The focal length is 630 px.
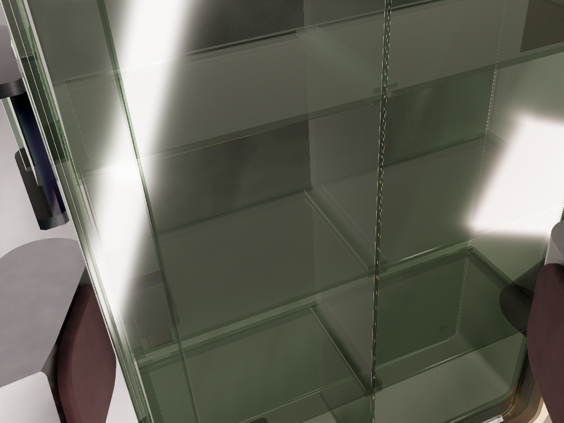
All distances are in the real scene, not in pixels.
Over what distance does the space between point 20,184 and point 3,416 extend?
0.097m

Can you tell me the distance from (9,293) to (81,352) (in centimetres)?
2.1

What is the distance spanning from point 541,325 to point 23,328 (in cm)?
11.1

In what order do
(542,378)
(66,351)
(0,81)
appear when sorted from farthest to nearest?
1. (542,378)
2. (66,351)
3. (0,81)

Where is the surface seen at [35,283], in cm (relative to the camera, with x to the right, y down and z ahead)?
(-5.3, 1.5, 13.5)

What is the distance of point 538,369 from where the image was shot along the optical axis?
145 millimetres

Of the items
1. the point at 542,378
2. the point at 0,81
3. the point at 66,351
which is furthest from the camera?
the point at 542,378

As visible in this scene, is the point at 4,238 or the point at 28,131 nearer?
the point at 28,131

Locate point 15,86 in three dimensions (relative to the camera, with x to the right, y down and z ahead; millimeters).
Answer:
(-38, -18, 89)

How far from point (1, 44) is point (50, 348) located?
0.055 metres

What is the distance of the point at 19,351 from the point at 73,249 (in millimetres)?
34

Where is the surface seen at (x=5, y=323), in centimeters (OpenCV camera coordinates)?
(-5.4, 2.2, 12.4)

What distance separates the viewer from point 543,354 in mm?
141

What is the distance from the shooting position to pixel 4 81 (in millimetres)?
89

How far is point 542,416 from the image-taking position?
1.626 feet

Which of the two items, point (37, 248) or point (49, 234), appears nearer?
point (37, 248)

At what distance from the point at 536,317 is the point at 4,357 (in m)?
0.114

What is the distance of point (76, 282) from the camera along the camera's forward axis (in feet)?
0.441

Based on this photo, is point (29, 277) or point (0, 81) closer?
point (0, 81)

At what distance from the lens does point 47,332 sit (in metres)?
0.121

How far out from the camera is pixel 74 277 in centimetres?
13.6

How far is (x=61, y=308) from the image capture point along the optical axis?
0.417 ft

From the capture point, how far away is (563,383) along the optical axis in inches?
5.10
